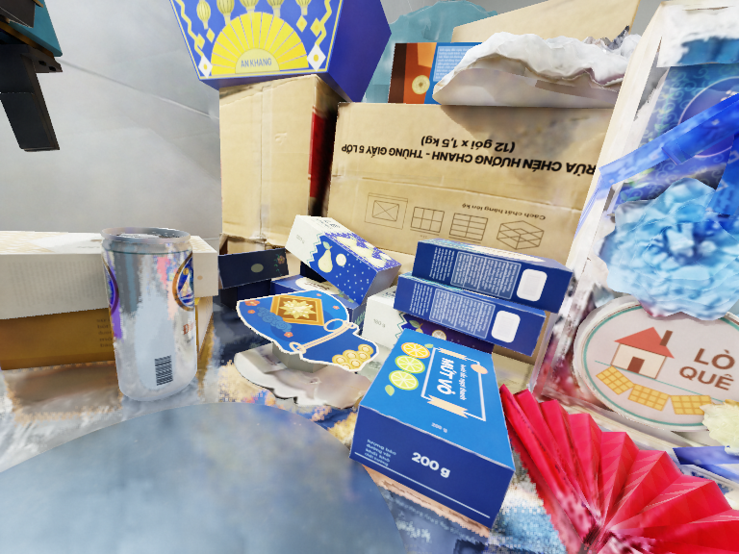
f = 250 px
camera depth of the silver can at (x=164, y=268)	18.3 centimeters.
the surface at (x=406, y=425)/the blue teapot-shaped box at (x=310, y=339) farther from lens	The blue teapot-shaped box at (x=310, y=339).
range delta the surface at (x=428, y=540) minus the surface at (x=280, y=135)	-30.4 centimeters.
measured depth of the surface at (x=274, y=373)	25.8 centimeters.
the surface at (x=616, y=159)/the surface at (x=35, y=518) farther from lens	The surface at (x=616, y=159).
